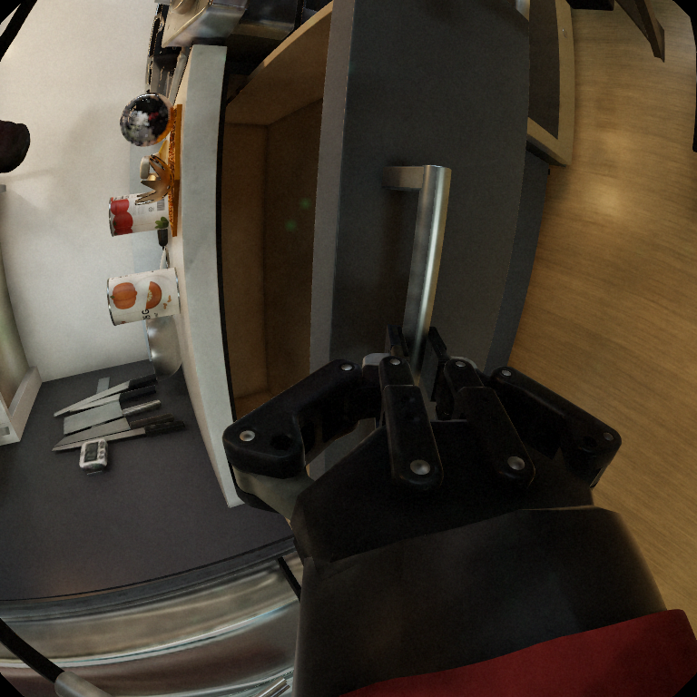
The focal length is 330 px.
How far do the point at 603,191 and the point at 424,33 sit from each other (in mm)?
818

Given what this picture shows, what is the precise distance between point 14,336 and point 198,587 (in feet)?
2.878

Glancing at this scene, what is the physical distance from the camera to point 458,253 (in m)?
0.194

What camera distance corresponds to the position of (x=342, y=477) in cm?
7.6

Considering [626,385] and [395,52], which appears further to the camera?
[626,385]

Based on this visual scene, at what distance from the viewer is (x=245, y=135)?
1.670 feet

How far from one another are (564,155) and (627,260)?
0.993ft

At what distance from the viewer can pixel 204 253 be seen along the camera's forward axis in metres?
0.331

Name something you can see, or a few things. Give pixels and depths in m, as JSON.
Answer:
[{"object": "orange slab", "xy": [175, 151], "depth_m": 0.272}, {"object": "pasta server", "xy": [161, 175], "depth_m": 0.273}, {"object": "shiny rounded utensil", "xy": [153, 124], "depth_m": 0.263}, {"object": "knife", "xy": [132, 433], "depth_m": 0.617}, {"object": "cleaver", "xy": [98, 412], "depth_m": 0.654}, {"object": "white pumpkin can", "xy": [146, 303], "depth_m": 0.412}]

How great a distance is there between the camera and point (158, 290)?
0.418 m

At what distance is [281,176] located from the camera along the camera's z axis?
1.654ft

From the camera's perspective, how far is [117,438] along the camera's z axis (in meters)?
0.591

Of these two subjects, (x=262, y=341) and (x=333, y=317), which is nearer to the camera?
(x=333, y=317)

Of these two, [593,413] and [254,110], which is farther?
[593,413]

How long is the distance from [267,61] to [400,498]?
14.96 inches

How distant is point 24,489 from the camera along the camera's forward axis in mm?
402

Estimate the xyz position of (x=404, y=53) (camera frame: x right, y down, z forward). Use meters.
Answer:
(0.028, -0.147, 0.115)

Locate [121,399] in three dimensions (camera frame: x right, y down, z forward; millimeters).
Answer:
(-594, 134, 709)
